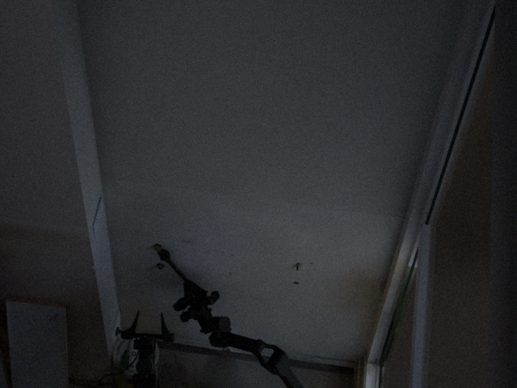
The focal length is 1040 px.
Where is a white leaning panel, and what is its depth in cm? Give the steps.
Position in the image: (31, 332)
Opposite edges: (8, 343), (67, 341)
Size in pixels = √((67 − 8)² + (343 − 341)²) = 59 px
Physical size ≈ 22.6 cm
Depth = focal length × physical size / size in pixels = 1040 × 22.6 / 59 = 398.4 cm
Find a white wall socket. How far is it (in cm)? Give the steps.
Position in the image: (97, 223)
Opposite edges: (93, 234), (102, 200)
Size in pixels = √((102 − 93)² + (234 − 200)²) = 35 px
Physical size ≈ 12.1 cm
Depth = focal length × physical size / size in pixels = 1040 × 12.1 / 35 = 359.5 cm
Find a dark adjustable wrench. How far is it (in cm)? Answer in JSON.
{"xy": [166, 257], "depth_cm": 371.9}
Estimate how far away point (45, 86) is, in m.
2.753
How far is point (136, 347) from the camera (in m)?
3.560
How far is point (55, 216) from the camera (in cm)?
326.5
